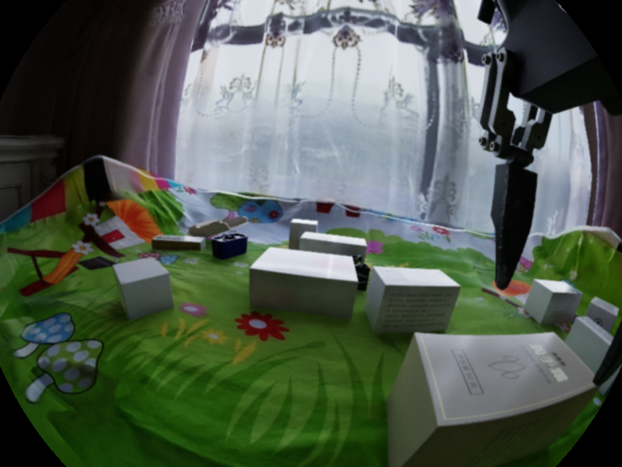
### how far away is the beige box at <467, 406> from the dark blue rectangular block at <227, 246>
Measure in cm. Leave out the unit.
27.9

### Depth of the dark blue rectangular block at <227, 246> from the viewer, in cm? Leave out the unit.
27.6

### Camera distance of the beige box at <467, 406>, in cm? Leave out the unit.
4.5

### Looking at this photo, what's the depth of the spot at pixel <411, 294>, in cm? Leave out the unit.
15.1

